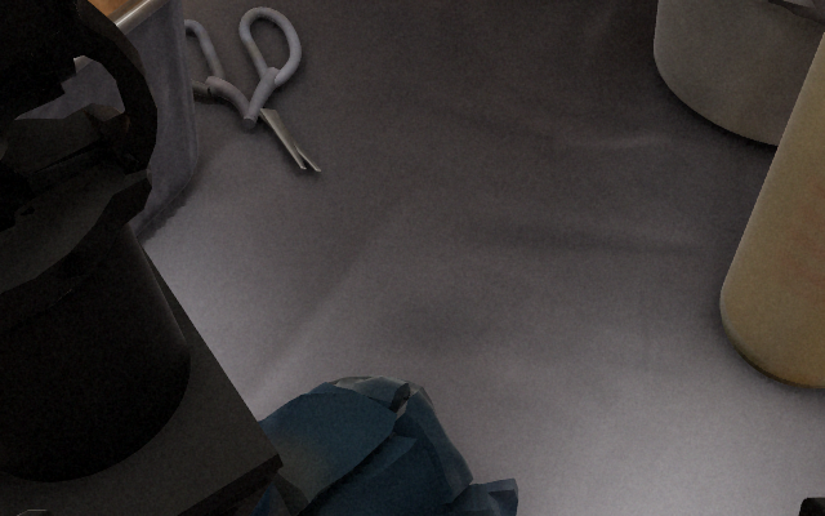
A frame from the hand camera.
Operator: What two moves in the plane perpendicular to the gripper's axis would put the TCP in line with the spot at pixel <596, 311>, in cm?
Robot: Go 10.2 cm right and 17.3 cm down.
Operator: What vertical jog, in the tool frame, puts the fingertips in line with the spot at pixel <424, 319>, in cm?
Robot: Move the gripper 17.5 cm down.
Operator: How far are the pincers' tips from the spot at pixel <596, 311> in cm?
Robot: 40.7 cm.
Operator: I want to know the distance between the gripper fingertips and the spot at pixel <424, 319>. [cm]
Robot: 39.0 cm, roughly.
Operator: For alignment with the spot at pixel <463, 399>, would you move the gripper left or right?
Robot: Pretty sure it's right.
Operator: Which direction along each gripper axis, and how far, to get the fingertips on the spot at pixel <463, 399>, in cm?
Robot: Go 2.6 cm right, 19.4 cm down and 30.0 cm forward.
